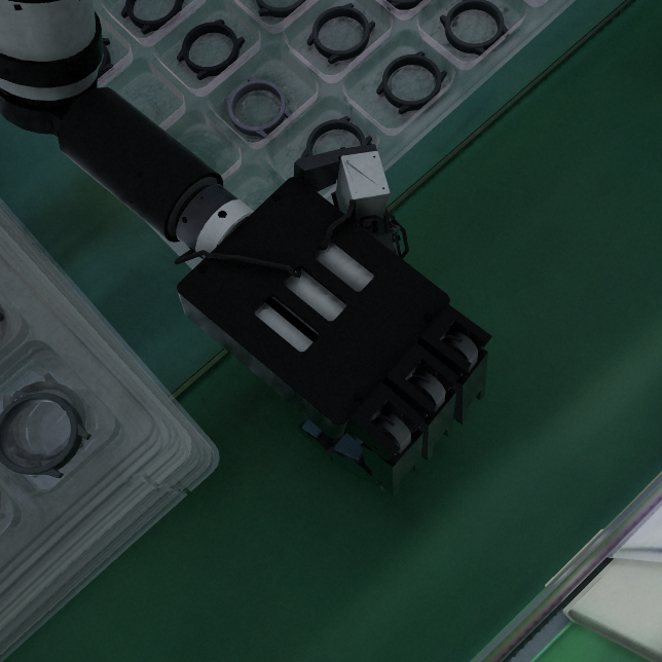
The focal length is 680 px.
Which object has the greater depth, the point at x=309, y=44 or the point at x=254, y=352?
the point at x=309, y=44

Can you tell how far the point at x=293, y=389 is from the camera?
approx. 14.3 inches

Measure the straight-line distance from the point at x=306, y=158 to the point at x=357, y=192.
approx. 1.4 inches

